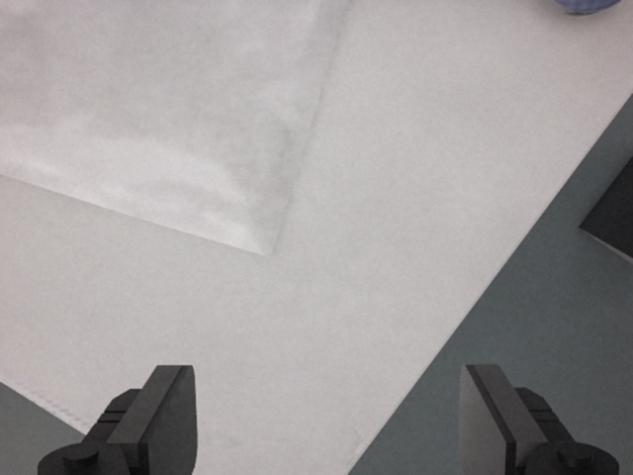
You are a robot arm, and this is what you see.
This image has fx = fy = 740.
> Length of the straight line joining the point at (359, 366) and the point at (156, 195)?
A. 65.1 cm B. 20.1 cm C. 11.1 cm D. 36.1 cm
C. 11.1 cm
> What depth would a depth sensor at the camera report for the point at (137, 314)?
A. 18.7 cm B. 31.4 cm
B. 31.4 cm
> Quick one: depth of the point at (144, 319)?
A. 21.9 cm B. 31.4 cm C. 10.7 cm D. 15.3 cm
B. 31.4 cm
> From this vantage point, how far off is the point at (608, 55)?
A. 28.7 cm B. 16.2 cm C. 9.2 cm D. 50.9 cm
A. 28.7 cm
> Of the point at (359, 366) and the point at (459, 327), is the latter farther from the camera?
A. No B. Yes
B. Yes
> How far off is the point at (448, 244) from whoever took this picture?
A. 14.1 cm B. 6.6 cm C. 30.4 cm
C. 30.4 cm
